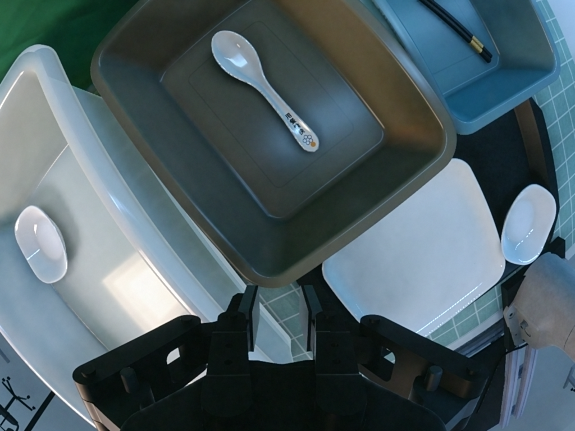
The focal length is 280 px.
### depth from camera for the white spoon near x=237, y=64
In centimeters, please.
26.7 centimetres

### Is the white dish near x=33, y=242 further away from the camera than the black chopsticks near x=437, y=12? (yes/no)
yes

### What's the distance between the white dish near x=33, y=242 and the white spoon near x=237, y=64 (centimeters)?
44.2 centimetres

